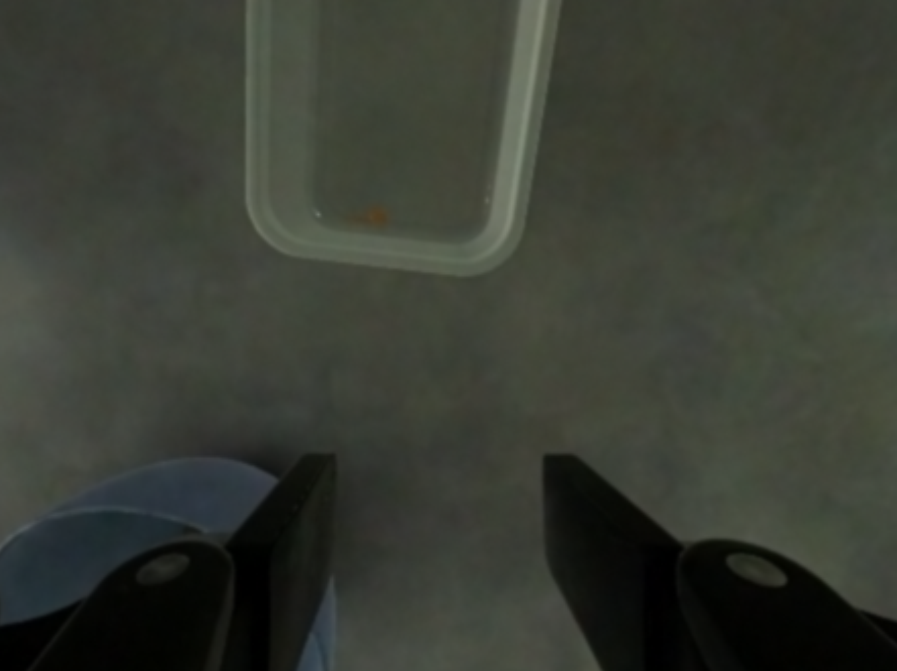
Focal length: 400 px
Determine how far the end effector tips are from point 855,23.
A) 14.7cm
B) 41.8cm
C) 8.7cm
D) 24.8cm
D
To point the jaws dead-on at point 499,545, how much should they move horizontally and vertically in the end effector's frame?
A) 4.1cm to the left, then 9.2cm down
B) 4.1cm to the left, then 9.2cm up
C) 4.1cm to the right, then 9.2cm up
D) 4.1cm to the right, then 9.2cm down
D
Forward gap along the tool axis between gripper tips and point 499,545?
A) 15.2cm
B) 25.4cm
A
